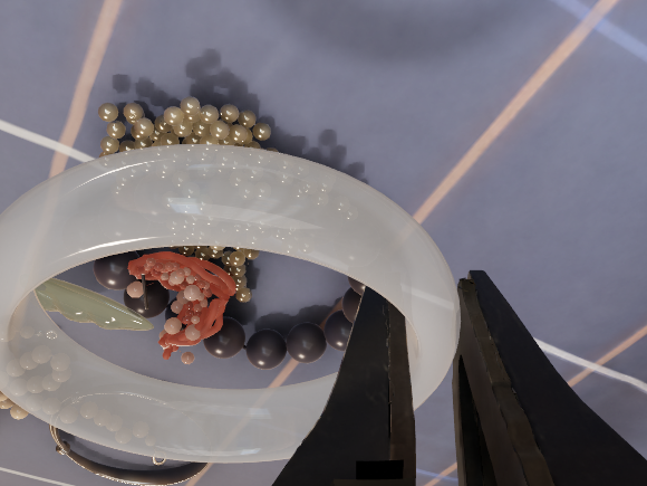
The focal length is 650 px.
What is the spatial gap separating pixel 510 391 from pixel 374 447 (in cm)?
1.9

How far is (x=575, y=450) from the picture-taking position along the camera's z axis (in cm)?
6.7

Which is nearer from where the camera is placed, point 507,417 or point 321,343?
point 507,417

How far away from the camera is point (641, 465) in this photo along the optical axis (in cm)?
6.5

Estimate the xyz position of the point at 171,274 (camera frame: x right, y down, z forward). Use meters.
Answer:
(-0.043, 0.009, 0.190)

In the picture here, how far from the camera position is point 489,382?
0.080m

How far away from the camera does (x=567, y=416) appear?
7.2 cm

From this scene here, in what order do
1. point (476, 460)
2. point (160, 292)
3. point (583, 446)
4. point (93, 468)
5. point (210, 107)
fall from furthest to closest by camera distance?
point (93, 468)
point (160, 292)
point (210, 107)
point (476, 460)
point (583, 446)

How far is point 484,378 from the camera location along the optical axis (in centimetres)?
8.3

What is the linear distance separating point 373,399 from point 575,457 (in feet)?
0.077

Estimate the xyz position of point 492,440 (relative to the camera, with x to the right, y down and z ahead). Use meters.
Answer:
(0.021, 0.024, 0.079)

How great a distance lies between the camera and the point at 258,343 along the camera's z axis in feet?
0.701

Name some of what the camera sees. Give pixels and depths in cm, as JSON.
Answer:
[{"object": "thin metal bangle", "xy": [173, 473], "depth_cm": 29.0}, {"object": "white jade bangle", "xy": [93, 403], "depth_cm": 11.9}, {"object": "metallic bead chain", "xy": [224, 127], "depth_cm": 15.4}]

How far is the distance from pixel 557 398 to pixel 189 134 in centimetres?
11.1

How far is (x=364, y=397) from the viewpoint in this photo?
0.079 meters

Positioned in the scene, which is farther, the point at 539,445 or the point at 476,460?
the point at 476,460

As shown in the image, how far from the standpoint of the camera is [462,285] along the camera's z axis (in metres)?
0.102
